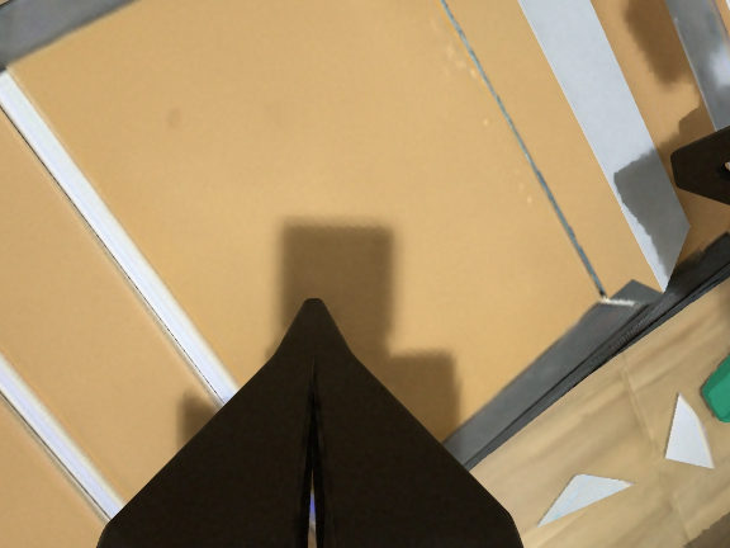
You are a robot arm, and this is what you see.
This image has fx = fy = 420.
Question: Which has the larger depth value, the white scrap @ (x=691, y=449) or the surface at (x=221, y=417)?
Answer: white scrap @ (x=691, y=449)

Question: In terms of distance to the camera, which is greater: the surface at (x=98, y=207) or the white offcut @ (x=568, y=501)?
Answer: white offcut @ (x=568, y=501)

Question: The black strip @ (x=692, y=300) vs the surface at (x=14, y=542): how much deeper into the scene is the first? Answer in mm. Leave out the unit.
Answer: 106

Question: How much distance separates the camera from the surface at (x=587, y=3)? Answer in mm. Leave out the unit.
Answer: 186

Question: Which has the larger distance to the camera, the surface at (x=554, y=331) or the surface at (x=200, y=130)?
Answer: surface at (x=554, y=331)

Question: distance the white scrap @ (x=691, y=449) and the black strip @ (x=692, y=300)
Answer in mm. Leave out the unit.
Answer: 81

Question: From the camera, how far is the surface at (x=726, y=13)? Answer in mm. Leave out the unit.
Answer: 223

